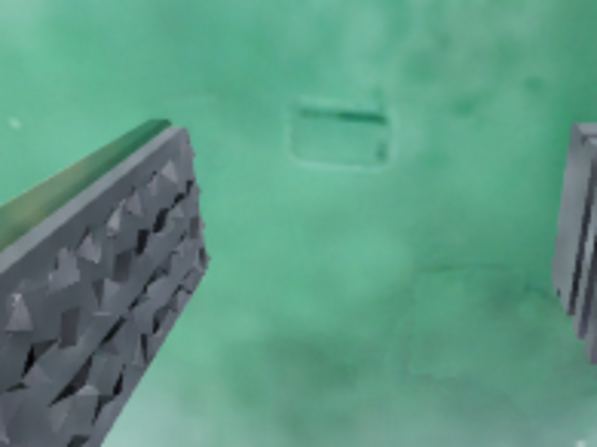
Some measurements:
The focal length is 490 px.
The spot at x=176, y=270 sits 0.067 meters from the camera.
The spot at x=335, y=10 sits 0.119 meters from the camera.
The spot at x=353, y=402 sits 0.236 meters from the camera.
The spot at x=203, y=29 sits 0.129 meters from the camera.
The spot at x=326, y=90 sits 0.135 meters from the camera.
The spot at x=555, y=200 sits 0.146 meters from the camera.
